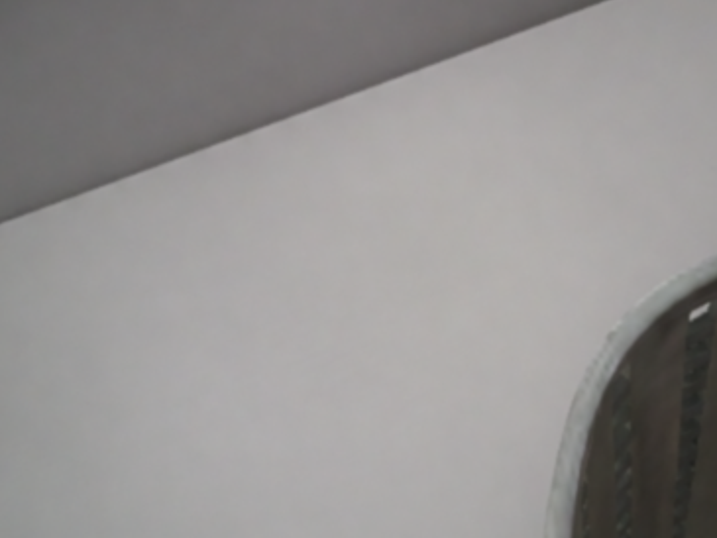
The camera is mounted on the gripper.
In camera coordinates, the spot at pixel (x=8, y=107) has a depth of 260mm.
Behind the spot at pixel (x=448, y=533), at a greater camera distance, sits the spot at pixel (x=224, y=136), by 53mm.
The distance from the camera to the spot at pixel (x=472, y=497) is 243mm.
